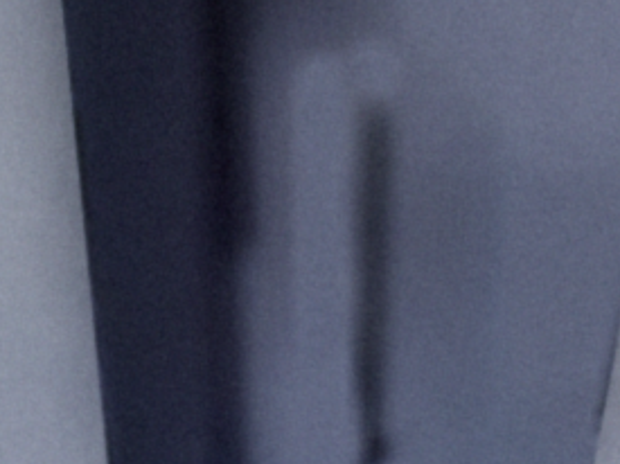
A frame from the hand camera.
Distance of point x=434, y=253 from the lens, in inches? 5.5 in
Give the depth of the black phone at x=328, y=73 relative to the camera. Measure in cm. 12.5 cm
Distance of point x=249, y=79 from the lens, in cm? 12.5 cm
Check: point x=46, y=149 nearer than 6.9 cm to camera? no
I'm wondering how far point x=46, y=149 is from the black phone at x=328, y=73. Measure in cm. 4.9 cm
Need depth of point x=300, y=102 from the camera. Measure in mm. 127 mm
